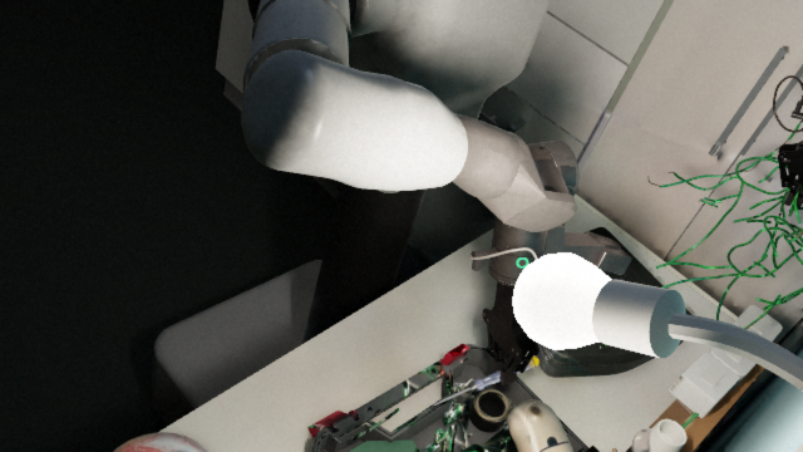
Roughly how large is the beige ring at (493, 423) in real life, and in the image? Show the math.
True span ≈ 5.4 cm
Edge pixels: (480, 426), (498, 390)
Span in pixels = √((498 − 480)² + (426 − 390)²) = 40 px
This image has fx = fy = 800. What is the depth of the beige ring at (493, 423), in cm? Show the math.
Depth = focal length × true span / span in pixels = 800 × 5.4 / 40 = 108.0 cm
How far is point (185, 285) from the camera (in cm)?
203.1
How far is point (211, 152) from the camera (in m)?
2.417
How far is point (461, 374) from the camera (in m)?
1.080
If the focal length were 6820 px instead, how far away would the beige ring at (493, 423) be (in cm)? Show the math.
Depth = focal length × true span / span in pixels = 6820 × 5.4 / 40 = 920.7 cm
